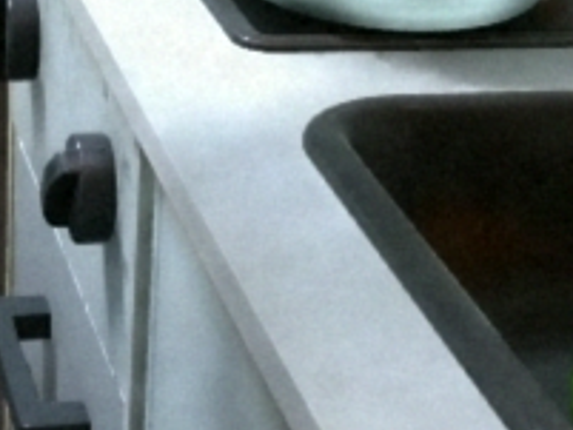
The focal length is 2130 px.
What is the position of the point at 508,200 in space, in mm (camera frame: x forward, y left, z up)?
(652, -68, 4)

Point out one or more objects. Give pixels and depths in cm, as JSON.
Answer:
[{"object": "oven knob", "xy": [89, 186], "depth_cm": 72.5}]

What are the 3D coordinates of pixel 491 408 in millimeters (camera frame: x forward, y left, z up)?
(466, -45, -42)

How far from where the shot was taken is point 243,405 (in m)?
0.557

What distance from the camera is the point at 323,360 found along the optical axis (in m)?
0.483

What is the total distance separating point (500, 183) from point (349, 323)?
16.0cm

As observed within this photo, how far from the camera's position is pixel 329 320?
504 millimetres

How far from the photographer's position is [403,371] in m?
0.481

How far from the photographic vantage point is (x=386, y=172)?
638 mm

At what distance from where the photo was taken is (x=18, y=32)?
0.883 meters

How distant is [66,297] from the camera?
0.850 m

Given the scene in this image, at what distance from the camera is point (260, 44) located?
0.692m

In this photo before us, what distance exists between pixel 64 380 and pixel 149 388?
0.626ft
